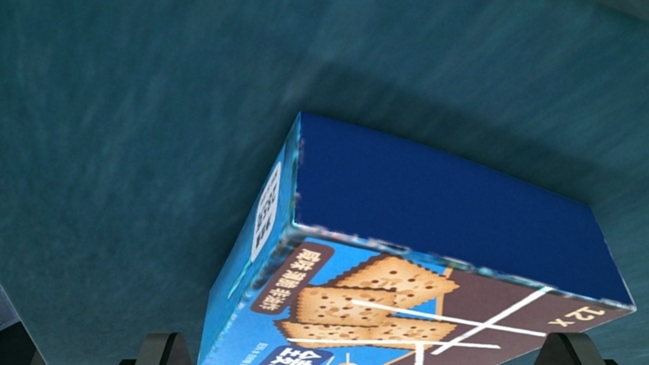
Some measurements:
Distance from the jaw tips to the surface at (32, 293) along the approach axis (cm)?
It's 12.2 centimetres.
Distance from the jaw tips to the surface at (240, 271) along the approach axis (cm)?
It's 6.3 centimetres.
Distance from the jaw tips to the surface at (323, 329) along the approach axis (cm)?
It's 5.0 centimetres.
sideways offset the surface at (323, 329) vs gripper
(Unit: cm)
My estimate is 1.0 centimetres to the left.
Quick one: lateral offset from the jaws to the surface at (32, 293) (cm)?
Close to 20.0 centimetres to the left.
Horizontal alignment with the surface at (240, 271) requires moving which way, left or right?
The answer is left.
